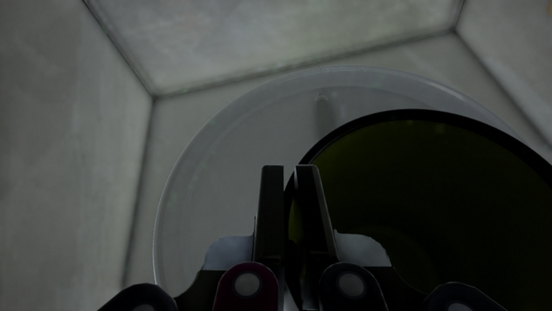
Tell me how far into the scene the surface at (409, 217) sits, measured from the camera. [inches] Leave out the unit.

7.1

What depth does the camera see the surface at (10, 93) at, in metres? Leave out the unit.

0.168

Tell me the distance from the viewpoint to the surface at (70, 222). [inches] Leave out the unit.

7.5

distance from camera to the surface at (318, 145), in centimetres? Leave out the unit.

10.4

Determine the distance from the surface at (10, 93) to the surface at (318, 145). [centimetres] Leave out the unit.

18.1

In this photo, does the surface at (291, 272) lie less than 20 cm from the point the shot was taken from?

Yes

